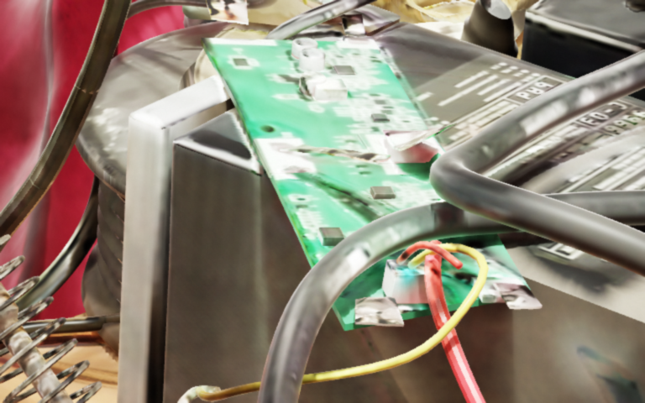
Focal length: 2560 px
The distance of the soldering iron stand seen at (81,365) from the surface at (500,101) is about 12.8 centimeters.
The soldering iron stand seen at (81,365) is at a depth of 66.5 centimeters.
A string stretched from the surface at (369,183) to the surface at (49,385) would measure 10.8 centimeters.
